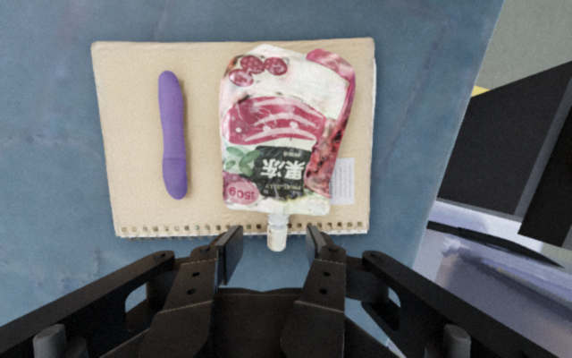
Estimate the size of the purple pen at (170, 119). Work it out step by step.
True size ≈ 6.1 cm
Opposite edges: (168, 70), (173, 158)
Size in pixels = sqrt((173 - 168)^2 + (158 - 70)^2) = 88 px
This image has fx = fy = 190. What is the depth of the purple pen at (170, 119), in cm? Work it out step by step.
Distance from the camera = focal length * true size / size in pixels = 190 * 6.1 / 88 = 13.2 cm
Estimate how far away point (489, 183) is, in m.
0.196
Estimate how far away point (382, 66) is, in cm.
15.7
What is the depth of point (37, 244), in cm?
17.7
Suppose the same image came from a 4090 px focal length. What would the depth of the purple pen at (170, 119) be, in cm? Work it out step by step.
Distance from the camera = focal length * true size / size in pixels = 4090 * 6.1 / 88 = 283.5 cm
